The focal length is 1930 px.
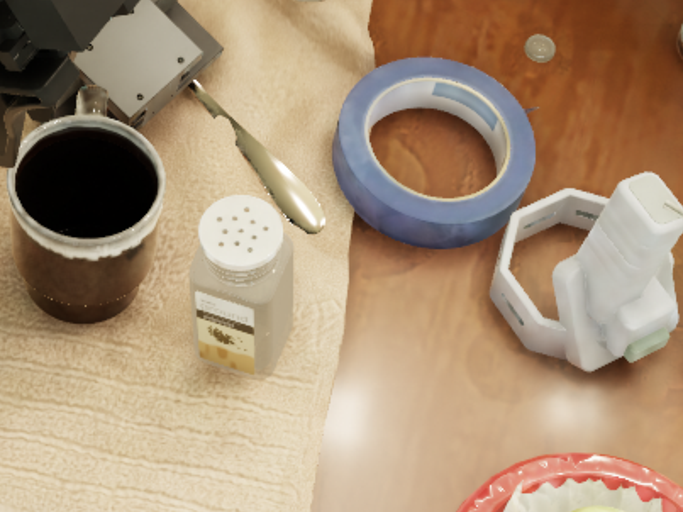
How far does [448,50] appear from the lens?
1.100 m

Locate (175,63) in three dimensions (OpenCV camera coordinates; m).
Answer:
(-0.086, -0.100, 1.002)

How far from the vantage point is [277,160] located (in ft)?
3.381

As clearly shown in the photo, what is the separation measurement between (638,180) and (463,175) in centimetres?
15.4

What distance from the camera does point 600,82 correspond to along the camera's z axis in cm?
110.1

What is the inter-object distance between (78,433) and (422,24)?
0.328 meters

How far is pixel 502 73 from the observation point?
1095 mm

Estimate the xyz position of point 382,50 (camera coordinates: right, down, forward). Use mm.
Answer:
(23, -116, 1094)

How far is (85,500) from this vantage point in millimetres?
917

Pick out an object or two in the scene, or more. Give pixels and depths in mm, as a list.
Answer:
- clear shaker jar [233,336]: 932 mm
- dark brown mug [100,211]: 983 mm

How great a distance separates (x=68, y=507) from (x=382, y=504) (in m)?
0.152

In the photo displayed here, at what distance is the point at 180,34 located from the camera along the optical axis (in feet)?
3.304

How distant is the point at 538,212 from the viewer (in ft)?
3.333

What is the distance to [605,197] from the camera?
1.058m
